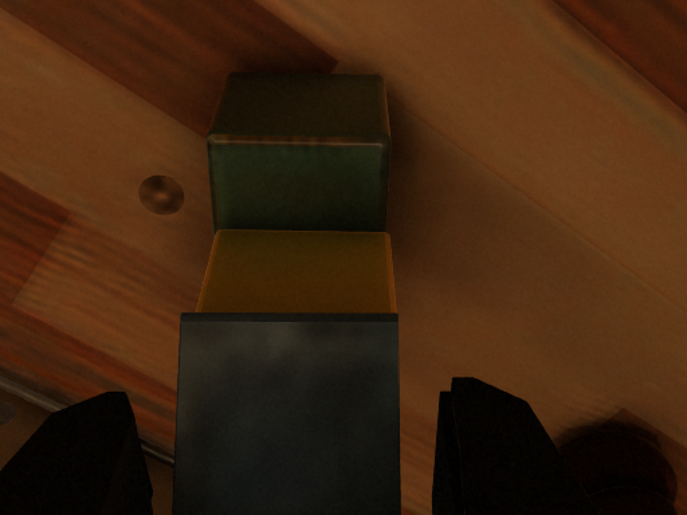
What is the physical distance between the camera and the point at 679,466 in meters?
0.21

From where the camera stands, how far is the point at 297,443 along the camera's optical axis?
10.4 centimetres

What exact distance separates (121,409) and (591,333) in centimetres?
11.6

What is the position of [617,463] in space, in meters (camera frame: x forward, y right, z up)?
(0.189, 0.065, -0.049)

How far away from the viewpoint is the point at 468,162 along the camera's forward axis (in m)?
0.16

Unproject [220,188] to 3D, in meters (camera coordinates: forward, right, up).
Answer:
(0.131, -0.020, 0.011)

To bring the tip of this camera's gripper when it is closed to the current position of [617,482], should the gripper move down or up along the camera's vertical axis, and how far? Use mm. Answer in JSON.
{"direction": "down", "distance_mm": 27}

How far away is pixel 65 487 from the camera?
92 millimetres

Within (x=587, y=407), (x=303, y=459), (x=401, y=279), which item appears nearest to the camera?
(x=303, y=459)

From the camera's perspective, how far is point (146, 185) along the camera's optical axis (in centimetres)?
16.3

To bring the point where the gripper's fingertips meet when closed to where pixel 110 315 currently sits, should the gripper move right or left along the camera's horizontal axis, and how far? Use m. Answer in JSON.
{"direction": "left", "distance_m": 0.045}

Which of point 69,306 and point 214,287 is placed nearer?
point 214,287

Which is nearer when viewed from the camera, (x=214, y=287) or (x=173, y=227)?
(x=214, y=287)

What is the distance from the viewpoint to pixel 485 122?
0.16 meters

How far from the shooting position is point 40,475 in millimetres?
94

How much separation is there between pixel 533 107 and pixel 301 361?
0.251 ft

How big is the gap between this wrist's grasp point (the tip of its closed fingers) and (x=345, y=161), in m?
0.04

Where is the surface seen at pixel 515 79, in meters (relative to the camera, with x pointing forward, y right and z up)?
(0.151, 0.032, 0.033)

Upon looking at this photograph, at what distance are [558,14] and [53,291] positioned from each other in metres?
0.12

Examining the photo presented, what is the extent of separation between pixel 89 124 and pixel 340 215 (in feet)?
0.19

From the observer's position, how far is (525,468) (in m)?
0.09

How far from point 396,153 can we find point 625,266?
0.06 m

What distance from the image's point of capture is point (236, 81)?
144 millimetres

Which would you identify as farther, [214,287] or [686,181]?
[686,181]

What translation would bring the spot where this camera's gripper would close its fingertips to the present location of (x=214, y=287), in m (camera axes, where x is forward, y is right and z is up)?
(0.005, -0.012, 0.021)

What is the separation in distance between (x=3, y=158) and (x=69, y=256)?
0.98 inches

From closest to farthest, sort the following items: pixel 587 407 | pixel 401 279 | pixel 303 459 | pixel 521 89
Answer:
pixel 303 459
pixel 521 89
pixel 401 279
pixel 587 407
